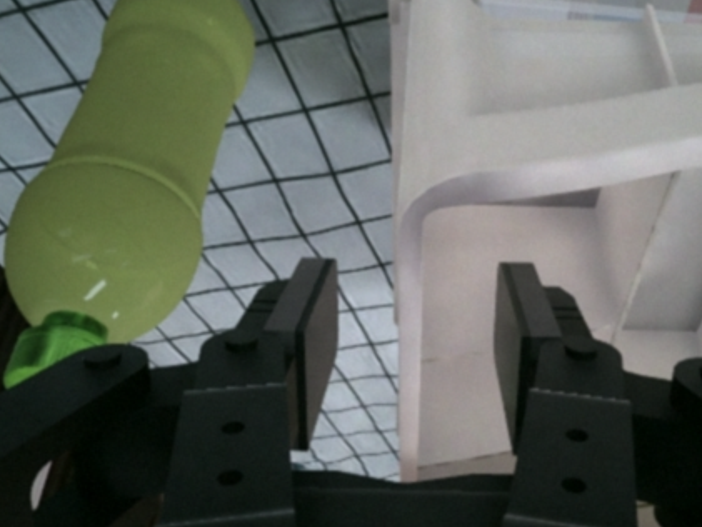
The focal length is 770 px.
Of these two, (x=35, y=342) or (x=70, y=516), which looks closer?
(x=70, y=516)

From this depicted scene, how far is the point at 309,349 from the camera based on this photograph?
128mm

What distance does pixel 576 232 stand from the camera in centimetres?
20.0

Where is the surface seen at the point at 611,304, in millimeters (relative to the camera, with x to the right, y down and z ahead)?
(65, 10, 185)

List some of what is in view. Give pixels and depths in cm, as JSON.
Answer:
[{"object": "green bottle", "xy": [115, 194], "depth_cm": 27.7}]

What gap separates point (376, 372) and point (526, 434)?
57.1 centimetres

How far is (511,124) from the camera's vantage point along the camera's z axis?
0.13 metres

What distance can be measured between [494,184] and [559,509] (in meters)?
0.07

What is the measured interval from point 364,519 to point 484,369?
6.63 inches

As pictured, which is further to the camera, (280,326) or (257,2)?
(257,2)

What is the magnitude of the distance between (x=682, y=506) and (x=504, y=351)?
44 millimetres

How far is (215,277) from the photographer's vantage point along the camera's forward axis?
563 mm

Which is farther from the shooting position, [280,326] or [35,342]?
[35,342]

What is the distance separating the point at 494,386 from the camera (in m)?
0.24

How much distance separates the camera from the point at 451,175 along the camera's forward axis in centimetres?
12.6

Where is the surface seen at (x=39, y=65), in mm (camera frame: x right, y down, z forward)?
(-165, -106, 428)

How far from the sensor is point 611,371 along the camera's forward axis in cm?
10.6

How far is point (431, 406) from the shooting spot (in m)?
0.24
